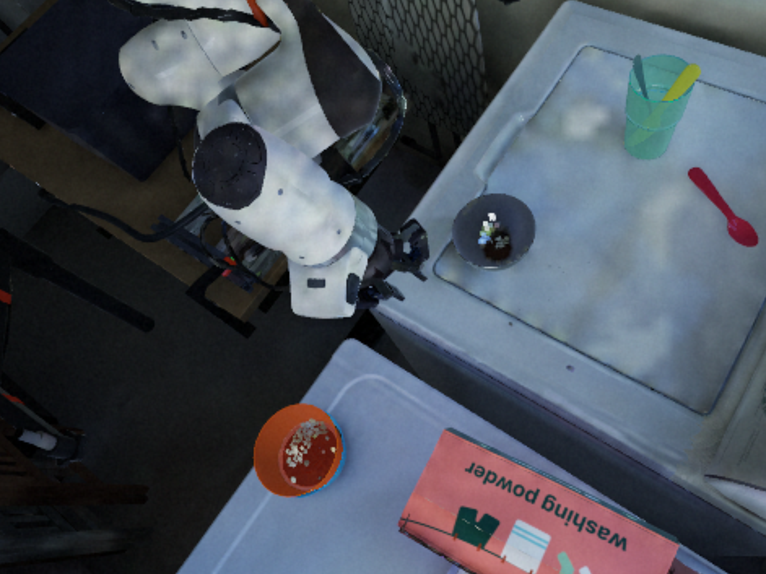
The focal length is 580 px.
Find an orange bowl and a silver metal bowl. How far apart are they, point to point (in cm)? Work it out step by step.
Orange bowl: at (264, 452), depth ~ 78.5 cm
Silver metal bowl: at (491, 223), depth ~ 89.7 cm
Gap across the image ~ 45.1 cm
Depth gap = 89.7 - 78.5 = 11.2 cm
Straight-line distance = sqrt(gap across the image**2 + depth gap**2) = sqrt(45.1**2 + 11.2**2) = 46.5 cm
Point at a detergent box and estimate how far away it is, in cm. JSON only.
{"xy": [467, 483], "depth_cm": 53.4}
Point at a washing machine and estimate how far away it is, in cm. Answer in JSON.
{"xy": [643, 246], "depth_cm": 85.0}
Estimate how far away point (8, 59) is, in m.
1.233
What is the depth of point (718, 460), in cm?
69.3
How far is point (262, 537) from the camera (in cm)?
78.2
